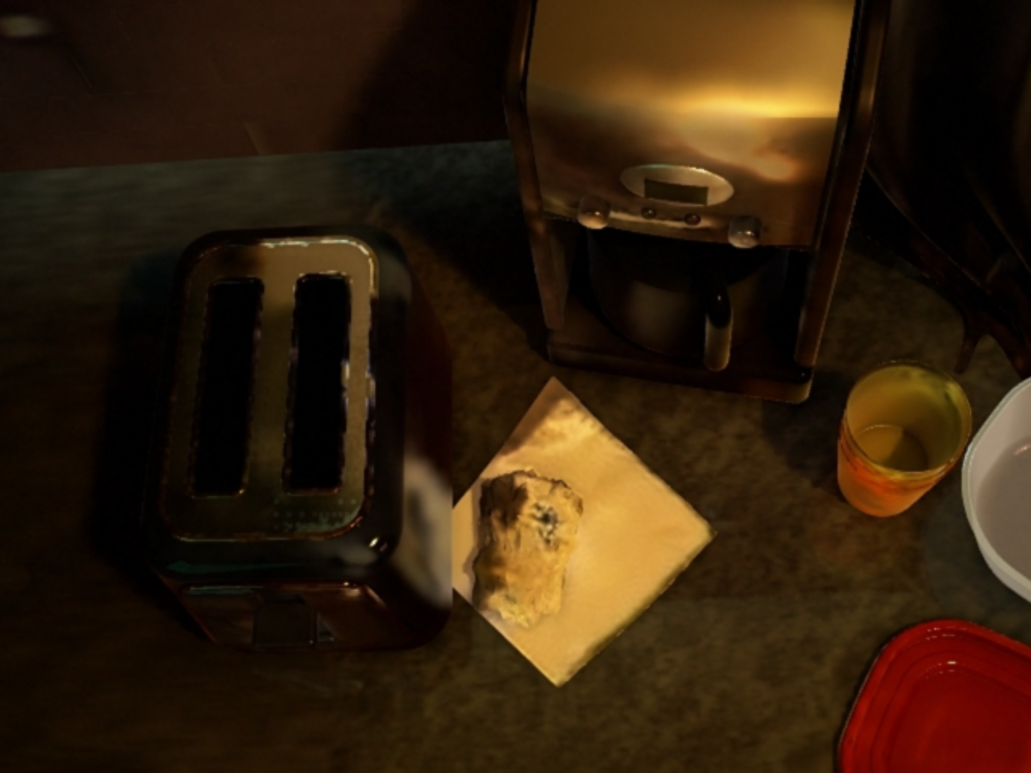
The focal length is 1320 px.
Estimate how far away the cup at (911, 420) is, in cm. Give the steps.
Real size ≈ 8.1 cm
Endpoints: (846, 420), (971, 420)
Apparent size = 971 - 846 = 125 px
Distance from the camera = focal length × real size / apparent size = 1320 × 8.1 / 125 = 85.5 cm
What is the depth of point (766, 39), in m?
0.658
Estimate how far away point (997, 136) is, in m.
0.827
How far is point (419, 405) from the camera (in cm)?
85.3
